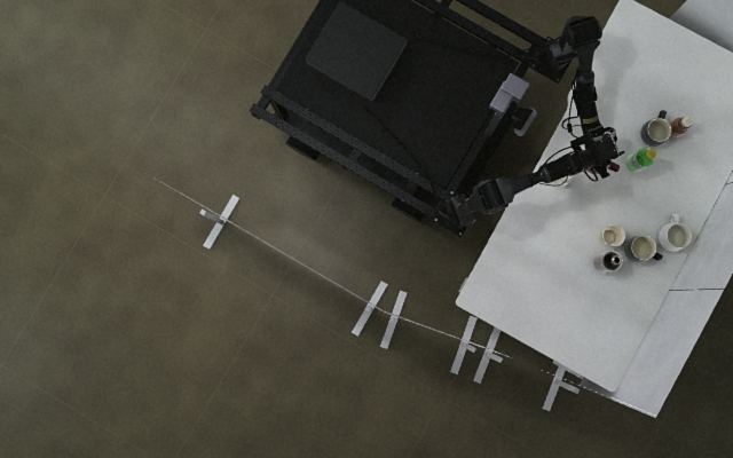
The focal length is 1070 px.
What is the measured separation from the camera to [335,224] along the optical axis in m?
4.33

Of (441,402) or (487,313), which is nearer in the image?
(487,313)

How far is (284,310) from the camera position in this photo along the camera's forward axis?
14.119 ft

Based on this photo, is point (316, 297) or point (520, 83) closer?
point (520, 83)

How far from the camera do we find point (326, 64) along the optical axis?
3541mm

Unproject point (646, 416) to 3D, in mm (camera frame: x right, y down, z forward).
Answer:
(1117, 747, 4248)

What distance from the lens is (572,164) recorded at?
3.10 metres

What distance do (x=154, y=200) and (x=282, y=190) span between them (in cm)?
52.5

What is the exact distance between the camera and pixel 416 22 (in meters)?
3.62

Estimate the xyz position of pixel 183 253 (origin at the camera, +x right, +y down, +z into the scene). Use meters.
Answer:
(-0.742, 0.100, 4.327)

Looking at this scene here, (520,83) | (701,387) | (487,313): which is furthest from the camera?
(701,387)

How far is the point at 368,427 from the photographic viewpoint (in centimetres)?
426.4

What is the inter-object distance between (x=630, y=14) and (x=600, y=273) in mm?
884

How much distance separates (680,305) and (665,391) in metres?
0.41

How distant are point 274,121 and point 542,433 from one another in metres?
1.69

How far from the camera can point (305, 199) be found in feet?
14.22

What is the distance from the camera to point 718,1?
11.135 ft
